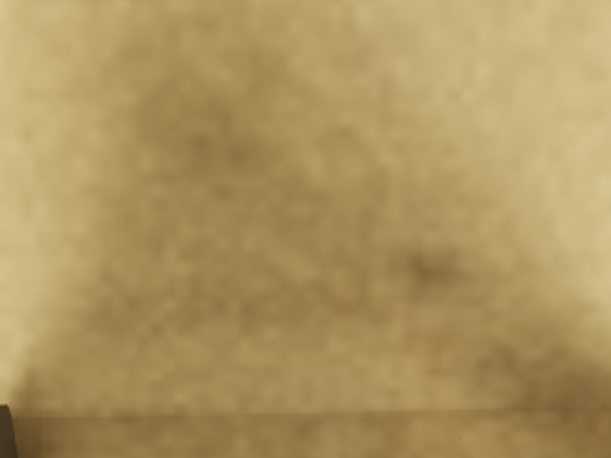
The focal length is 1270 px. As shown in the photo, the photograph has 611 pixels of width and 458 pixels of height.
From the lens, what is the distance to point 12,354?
109 millimetres

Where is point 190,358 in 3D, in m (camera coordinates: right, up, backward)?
(-0.010, -0.011, -0.109)

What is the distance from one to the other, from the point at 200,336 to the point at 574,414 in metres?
0.034

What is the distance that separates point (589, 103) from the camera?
106 mm

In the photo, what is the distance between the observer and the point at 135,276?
0.354ft

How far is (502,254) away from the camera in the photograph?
0.109 metres

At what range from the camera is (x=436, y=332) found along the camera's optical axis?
11.0cm

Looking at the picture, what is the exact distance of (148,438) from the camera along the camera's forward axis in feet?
0.362

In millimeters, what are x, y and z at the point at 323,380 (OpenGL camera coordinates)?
(2, -13, -110)

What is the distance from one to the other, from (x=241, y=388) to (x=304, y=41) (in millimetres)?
30

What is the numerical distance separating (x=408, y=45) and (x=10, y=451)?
0.047m

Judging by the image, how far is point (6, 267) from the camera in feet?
0.352

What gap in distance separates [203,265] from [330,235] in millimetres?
11

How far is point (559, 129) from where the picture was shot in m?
0.106

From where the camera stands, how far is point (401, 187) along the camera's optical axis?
0.351 ft

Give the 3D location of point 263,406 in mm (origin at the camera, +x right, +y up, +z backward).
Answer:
(-4, -16, -111)
